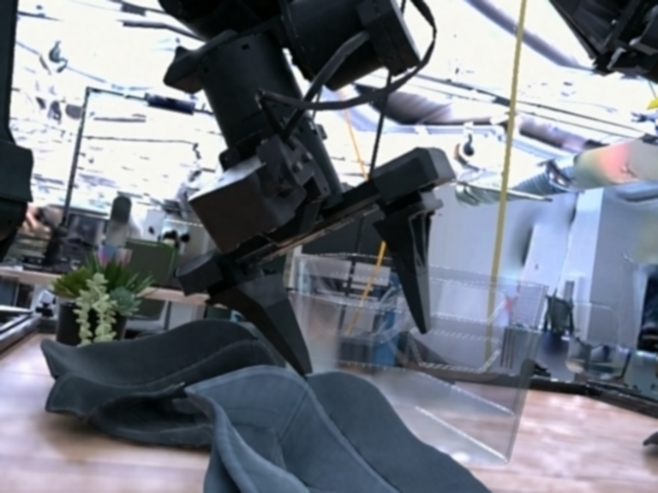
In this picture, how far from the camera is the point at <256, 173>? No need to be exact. 13 in
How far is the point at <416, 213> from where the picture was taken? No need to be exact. 14 in
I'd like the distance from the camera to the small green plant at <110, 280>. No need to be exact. 29 in
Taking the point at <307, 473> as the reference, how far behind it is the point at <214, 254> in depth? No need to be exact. 3 in
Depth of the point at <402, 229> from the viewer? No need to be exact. 14 in
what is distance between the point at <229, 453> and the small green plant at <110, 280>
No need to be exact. 21 in
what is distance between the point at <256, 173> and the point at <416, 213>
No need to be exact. 4 in
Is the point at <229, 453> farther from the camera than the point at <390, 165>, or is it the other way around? the point at <390, 165>
